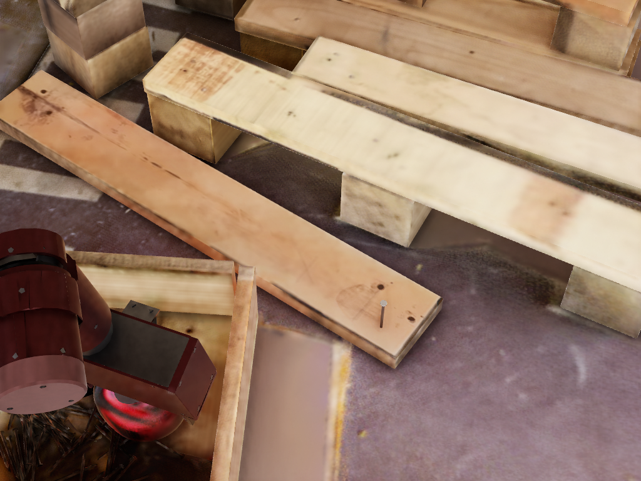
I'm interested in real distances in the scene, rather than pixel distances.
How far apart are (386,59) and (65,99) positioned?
1.215ft

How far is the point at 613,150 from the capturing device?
106.6 centimetres

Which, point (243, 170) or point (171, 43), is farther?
point (171, 43)

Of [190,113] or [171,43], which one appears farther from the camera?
[171,43]

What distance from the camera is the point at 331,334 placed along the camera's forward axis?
104.1cm

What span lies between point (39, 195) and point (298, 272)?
30.7 cm

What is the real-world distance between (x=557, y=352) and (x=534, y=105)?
0.856 feet

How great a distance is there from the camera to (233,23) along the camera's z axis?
4.336 feet

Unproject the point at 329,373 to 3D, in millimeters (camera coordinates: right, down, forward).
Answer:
(9, 128, 1014)

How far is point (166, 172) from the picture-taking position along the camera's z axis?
114.2 cm

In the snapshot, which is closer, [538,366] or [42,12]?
[538,366]

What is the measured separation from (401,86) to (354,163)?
0.398 feet

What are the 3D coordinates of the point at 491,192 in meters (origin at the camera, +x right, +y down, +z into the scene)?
(0.168, -0.047, 1.036)

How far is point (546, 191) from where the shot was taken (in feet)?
3.406

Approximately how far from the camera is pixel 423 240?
111.4 cm

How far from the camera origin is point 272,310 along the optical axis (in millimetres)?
1058

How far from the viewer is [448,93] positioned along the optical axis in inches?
43.89
